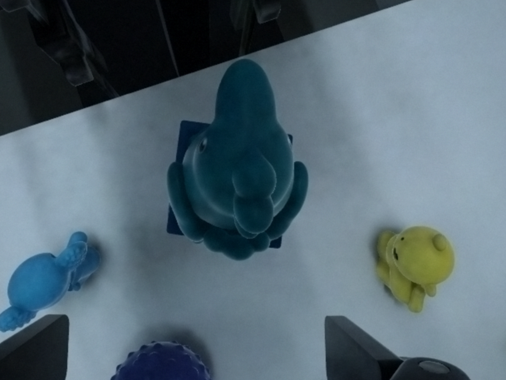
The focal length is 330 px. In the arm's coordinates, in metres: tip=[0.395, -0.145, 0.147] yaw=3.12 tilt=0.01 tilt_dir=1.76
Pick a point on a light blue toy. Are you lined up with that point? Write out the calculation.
Light blue toy: at (36, 283)
Where the gripper would land: (207, 257)
Gap right in the image: about -0.113 m
Gap up in the image: about -0.004 m
Image right, in the arm's axes = (cos(yaw), sin(yaw)) = (cos(3.12), sin(3.12)) = (-1.000, 0.022)
Image up, in the arm's axes = (-sin(yaw), cos(yaw)) = (-0.022, -1.000)
Move = gap right * image right + gap up * image up = -0.113 * (-1.000, 0.022) + (-0.004) * (-0.022, -1.000) = (0.113, 0.002) m
New position = tip + move = (0.395, -0.145) + (0.113, 0.002) = (0.508, -0.143) m
Distance to move = sqrt(0.113^2 + 0.002^2) = 0.113 m
Lined up (within 0.02 m)? 0.113 >= 0.02, so no
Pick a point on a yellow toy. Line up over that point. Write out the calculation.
Yellow toy: at (405, 264)
Where the gripper would land: (207, 257)
Gap right in the image: about 0.151 m
Gap up in the image: about 0.004 m
Image right, in the arm's axes = (cos(yaw), sin(yaw)) = (cos(3.12), sin(3.12)) = (-1.000, 0.022)
Image up, in the arm's axes = (-sin(yaw), cos(yaw)) = (-0.022, -1.000)
Move = gap right * image right + gap up * image up = 0.151 * (-1.000, 0.022) + 0.004 * (-0.022, -1.000) = (-0.151, -0.001) m
New position = tip + move = (0.395, -0.145) + (-0.151, -0.001) = (0.244, -0.146) m
Distance to move = sqrt((-0.151)^2 + (-0.001)^2) = 0.151 m
Lined up before the move (within 0.02 m)? 0.151 >= 0.02, so no
